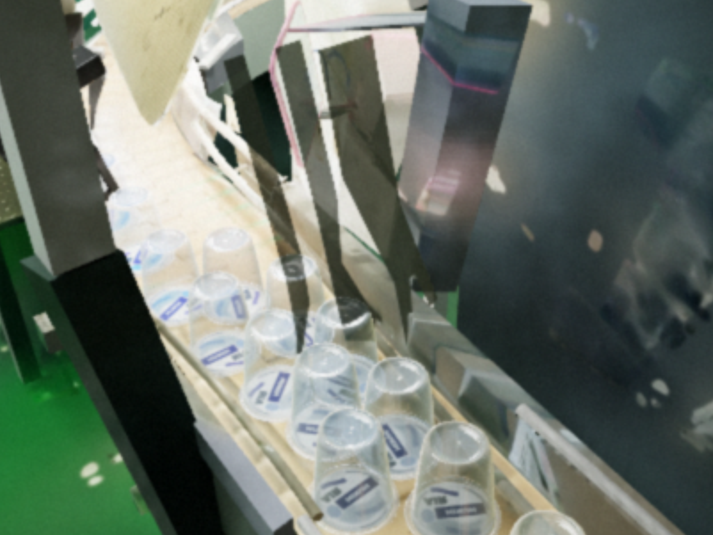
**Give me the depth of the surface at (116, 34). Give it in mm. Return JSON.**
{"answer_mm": 996}

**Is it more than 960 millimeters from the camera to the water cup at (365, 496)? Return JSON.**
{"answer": false}

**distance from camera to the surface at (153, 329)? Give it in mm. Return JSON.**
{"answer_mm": 638}

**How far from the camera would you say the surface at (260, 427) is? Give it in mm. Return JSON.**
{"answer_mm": 730}

